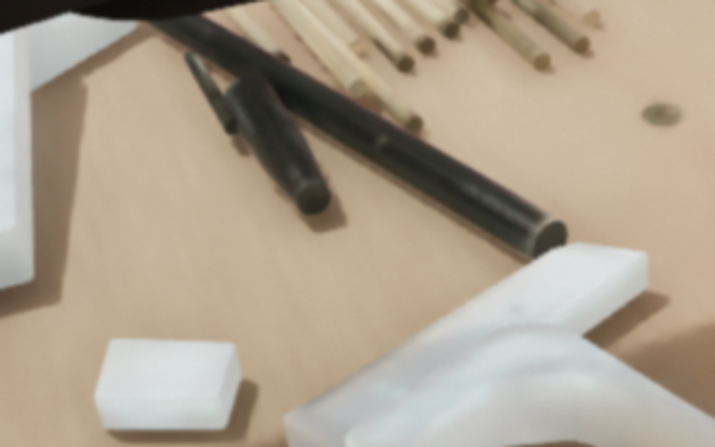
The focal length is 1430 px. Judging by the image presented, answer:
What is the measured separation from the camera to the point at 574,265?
0.246 metres

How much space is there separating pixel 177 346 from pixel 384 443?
5.1 centimetres

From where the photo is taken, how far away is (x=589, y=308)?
241mm

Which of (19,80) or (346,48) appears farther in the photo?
(346,48)

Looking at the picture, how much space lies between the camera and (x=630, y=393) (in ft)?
0.688

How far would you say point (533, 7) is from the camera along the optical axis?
33.5cm

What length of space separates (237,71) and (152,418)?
0.110 m

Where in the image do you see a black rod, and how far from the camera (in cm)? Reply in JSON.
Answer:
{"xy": [524, 217], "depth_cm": 25.9}

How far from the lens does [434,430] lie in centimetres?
21.1

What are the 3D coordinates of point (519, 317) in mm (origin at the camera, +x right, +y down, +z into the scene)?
(27, 15, 237)

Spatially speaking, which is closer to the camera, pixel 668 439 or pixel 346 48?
pixel 668 439

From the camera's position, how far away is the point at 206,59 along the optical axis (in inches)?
13.21

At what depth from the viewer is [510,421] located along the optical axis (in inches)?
8.67

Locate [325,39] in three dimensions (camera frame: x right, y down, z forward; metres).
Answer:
(-0.007, -0.042, 0.327)

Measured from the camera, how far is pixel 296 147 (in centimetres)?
28.5

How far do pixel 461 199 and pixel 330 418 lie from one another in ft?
0.206

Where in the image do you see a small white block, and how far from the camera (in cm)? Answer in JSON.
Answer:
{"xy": [131, 389], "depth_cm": 23.6}

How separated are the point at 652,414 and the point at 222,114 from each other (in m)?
0.130
